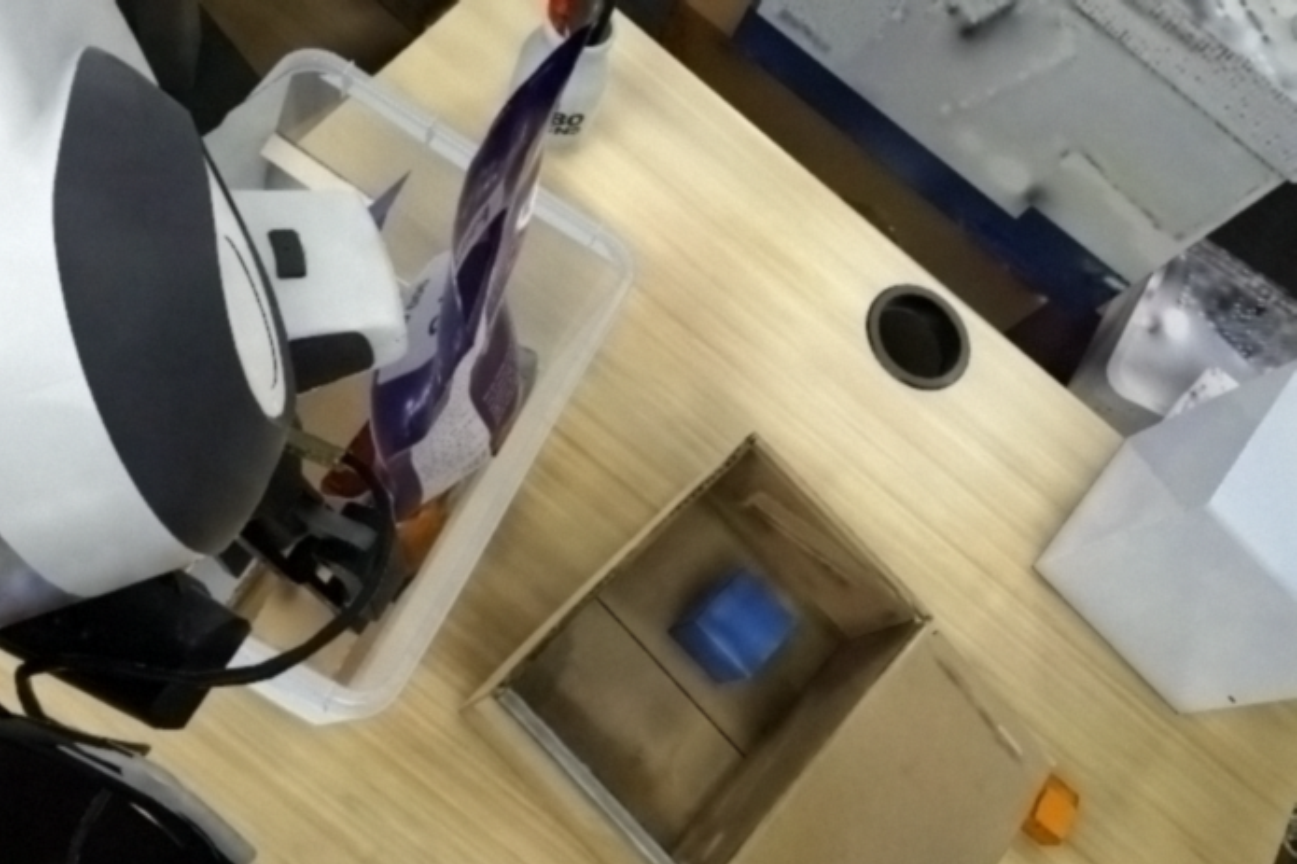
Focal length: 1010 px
Compute the depth of the blue block in camera coordinates. (in centimeters) A rough figure will do. Answer: 64
depth from camera for the purple snack bag at (420,426)
(in centimeters) A rough figure will do. Answer: 50
the blue block how wide
(in centimeters) A rough figure will do. Answer: 7
Estimate how far from the lens the cardboard box at (678,779) is. (in centimeters) A rough figure will do. Answer: 66
